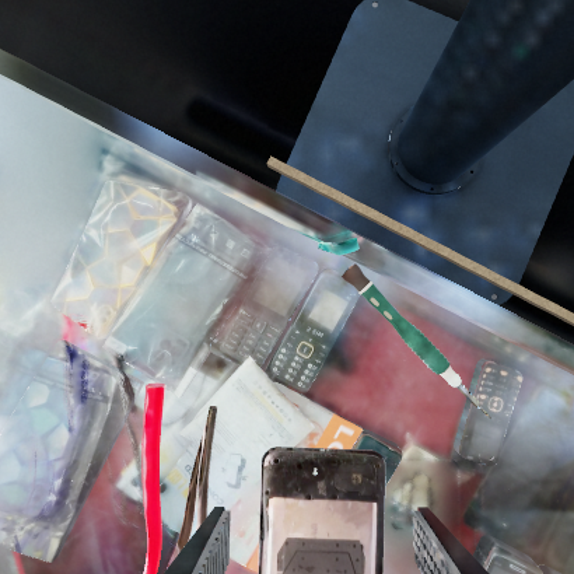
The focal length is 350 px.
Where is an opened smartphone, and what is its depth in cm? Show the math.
Position in the image: (314, 543)
Edge pixels: (259, 538), (383, 541)
Apparent span = sqrt((383 - 259)^2 + (541 - 538)^2) = 124 px
Physical span: about 7.1 cm
Distance = focal length * physical span / apparent span = 350 * 7.1 / 124 = 20.0 cm
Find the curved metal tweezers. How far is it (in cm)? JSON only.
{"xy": [203, 458], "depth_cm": 20.7}
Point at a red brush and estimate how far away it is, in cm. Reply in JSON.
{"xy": [154, 427], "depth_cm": 20.4}
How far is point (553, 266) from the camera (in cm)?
97.6
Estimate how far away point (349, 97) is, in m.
0.725
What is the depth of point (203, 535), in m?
0.137
